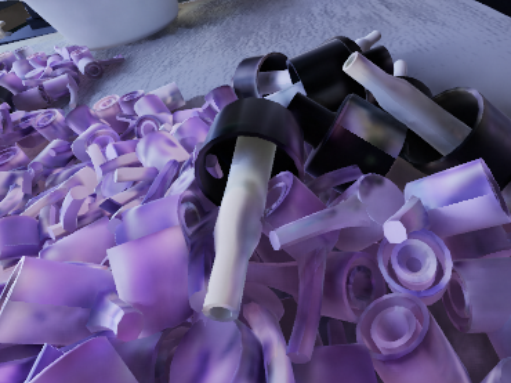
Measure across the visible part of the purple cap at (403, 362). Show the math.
Real size ≈ 1.5 cm
Opposite edges: (381, 377), (445, 336)
Size in pixels = sqrt((445 - 381)^2 + (377 - 336)^2) = 76 px
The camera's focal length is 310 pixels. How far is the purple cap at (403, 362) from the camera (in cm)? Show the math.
Depth = focal length * real size / size in pixels = 310 * 1.5 / 76 = 6.1 cm
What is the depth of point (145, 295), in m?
0.06
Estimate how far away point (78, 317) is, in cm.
6.4
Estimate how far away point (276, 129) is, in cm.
8.1
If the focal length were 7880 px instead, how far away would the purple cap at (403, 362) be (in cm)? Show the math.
Depth = focal length * real size / size in pixels = 7880 * 1.5 / 76 = 155.5 cm
